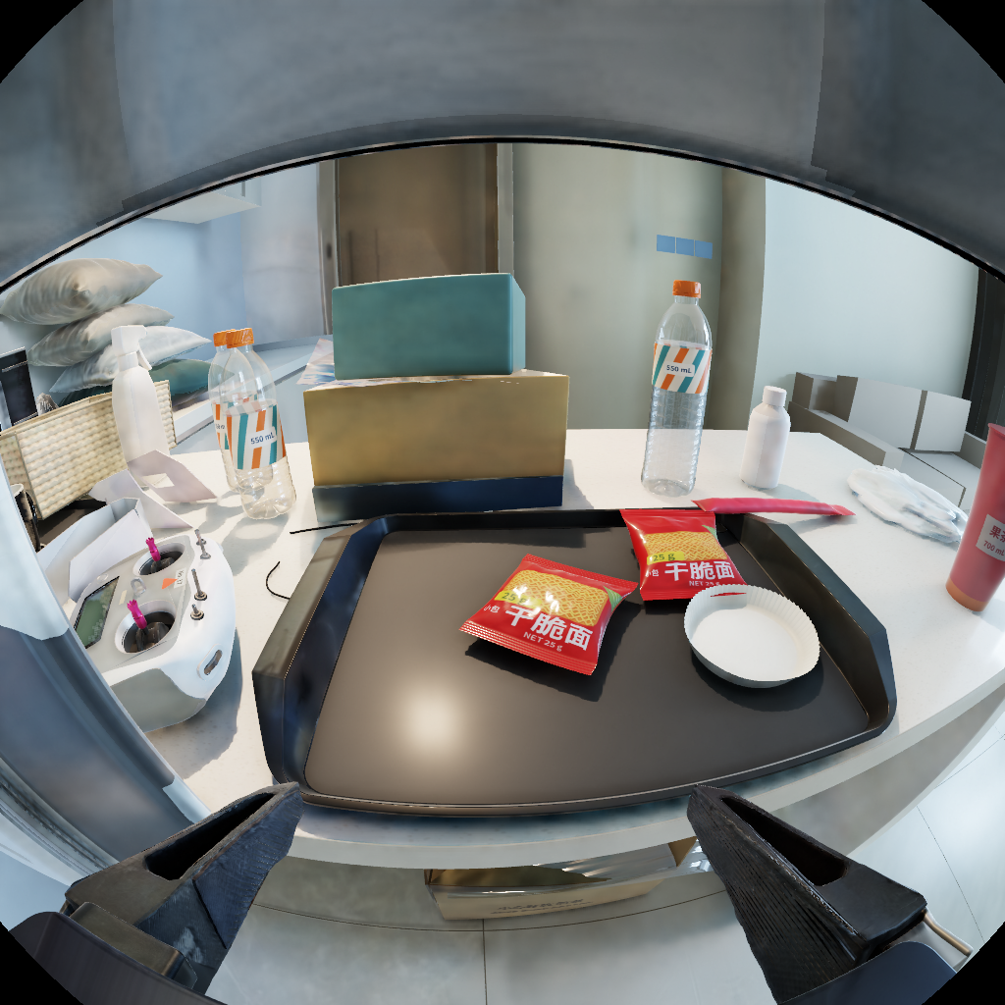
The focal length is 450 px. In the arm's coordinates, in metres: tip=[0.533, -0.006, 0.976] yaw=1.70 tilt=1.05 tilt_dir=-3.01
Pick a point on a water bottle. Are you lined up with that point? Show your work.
Water bottle: at (691, 356)
Spot straight below the gripper: (506, 980)
Error right in the picture ~ 0.200 m
Error up in the picture ~ 0.395 m
Picture right, in the arm's axes = (cos(yaw), sin(yaw)) = (cos(1.70), sin(1.70)) = (-0.129, 0.992)
Picture up, in the arm's axes = (-sin(yaw), cos(yaw)) = (-0.992, -0.129)
Move = error right * picture right + error up * picture up = 0.200 * (-0.129, 0.992) + 0.395 * (-0.992, -0.129) = (-0.418, 0.147) m
Target = tip + move = (0.533, -0.006) + (-0.418, 0.147) = (0.115, 0.141) m
Distance to move = sqrt((-0.418)**2 + 0.147**2) = 0.443 m
Lined up (within 0.02 m)? 0.443 >= 0.02, so no
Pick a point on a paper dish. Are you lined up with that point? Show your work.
Paper dish: at (775, 634)
Spot straight below the gripper: (506, 980)
Error right in the picture ~ 0.205 m
Error up in the picture ~ 0.161 m
Picture right, in the arm's axes = (cos(yaw), sin(yaw)) = (cos(1.70), sin(1.70)) = (-0.129, 0.992)
Picture up, in the arm's axes = (-sin(yaw), cos(yaw)) = (-0.992, -0.129)
Move = error right * picture right + error up * picture up = 0.205 * (-0.129, 0.992) + 0.161 * (-0.992, -0.129) = (-0.186, 0.183) m
Target = tip + move = (0.533, -0.006) + (-0.186, 0.183) = (0.347, 0.177) m
Distance to move = sqrt((-0.186)**2 + 0.183**2) = 0.261 m
Lined up (within 0.02 m)? 0.261 >= 0.02, so no
